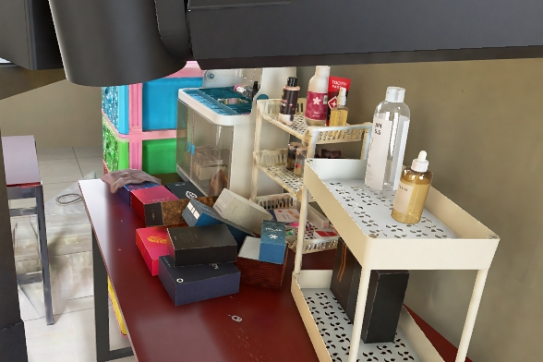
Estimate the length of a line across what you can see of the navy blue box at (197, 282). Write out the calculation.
True size ~ 17.9 cm
Edge pixels: (159, 278), (239, 287)
Size in the image = sqrt((239 - 159)**2 + (287 - 278)**2) = 81 px
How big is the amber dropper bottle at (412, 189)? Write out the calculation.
True size ~ 9.5 cm
Edge pixels: (404, 223), (418, 170)
Size in the image = sqrt((418 - 404)**2 + (223 - 170)**2) = 55 px
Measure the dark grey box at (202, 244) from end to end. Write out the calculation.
True size ~ 16.0 cm
Edge pixels: (167, 247), (236, 243)
Size in the image = sqrt((236 - 167)**2 + (247 - 243)**2) = 69 px
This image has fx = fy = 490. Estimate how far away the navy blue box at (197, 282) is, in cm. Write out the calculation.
Distance = focal length * true size / size in the image = 490 * 17.9 / 81 = 108.3 cm
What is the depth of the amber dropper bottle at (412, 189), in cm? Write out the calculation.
Distance = focal length * true size / size in the image = 490 * 9.5 / 55 = 84.6 cm
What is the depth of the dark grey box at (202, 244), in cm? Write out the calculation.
Distance = focal length * true size / size in the image = 490 * 16.0 / 69 = 113.6 cm
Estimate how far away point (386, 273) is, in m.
0.881
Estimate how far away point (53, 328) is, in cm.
203.9
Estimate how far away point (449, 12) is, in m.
0.376
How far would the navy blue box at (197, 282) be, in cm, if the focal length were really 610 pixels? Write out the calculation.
Distance = focal length * true size / size in the image = 610 * 17.9 / 81 = 134.8 cm
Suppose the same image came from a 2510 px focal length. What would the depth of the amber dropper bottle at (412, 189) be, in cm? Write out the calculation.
Distance = focal length * true size / size in the image = 2510 * 9.5 / 55 = 433.5 cm
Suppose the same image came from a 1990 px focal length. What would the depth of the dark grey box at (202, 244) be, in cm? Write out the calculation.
Distance = focal length * true size / size in the image = 1990 * 16.0 / 69 = 461.4 cm
